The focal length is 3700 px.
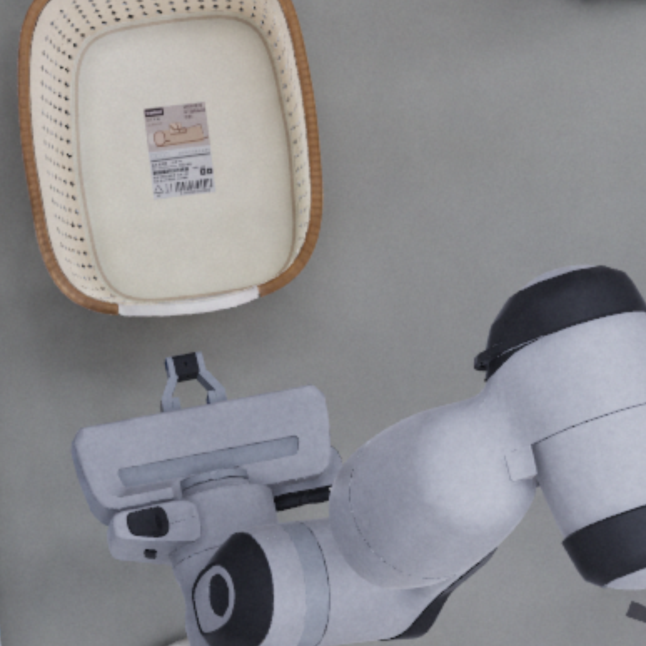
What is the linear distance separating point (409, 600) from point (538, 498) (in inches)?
15.07

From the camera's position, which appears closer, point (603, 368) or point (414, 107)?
point (603, 368)

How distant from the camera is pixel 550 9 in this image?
124.15 inches

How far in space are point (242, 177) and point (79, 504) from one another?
1.017 feet

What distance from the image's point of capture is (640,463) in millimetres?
2406

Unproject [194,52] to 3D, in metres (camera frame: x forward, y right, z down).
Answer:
(3.158, -0.110, -0.231)

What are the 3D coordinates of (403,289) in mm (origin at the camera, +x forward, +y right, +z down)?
(3136, 68, -28)

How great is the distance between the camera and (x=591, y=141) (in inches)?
123.62

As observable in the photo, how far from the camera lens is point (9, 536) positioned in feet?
10.275

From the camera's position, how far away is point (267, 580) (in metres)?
2.712

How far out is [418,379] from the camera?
3127 mm

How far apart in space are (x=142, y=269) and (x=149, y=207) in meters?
0.053

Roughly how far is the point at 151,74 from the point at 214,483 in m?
0.464

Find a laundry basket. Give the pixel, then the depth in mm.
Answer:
(202,111), 3149 mm

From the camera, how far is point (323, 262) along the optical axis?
314.1 cm

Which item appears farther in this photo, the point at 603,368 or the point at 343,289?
the point at 343,289

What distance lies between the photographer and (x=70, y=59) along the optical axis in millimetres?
3153
